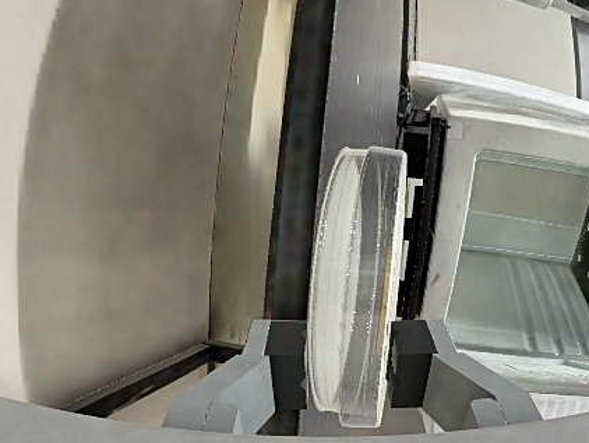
Tell me if point 348,37 is nearer to the camera than 20 centimetres. yes
Tell me if the petri dish at 383,250 is nearer to the camera than 16 centimetres. yes
Tell me if point 85,408 is nearer to the camera than 12 centimetres. no
Tell me if point 284,333 is nearer to the camera than 20 centimetres. yes
Tell me if point 438,76 is nearer to the camera than 23 centimetres. no
Tell me if point 564,324 is nearer to the camera than 20 centimetres. no
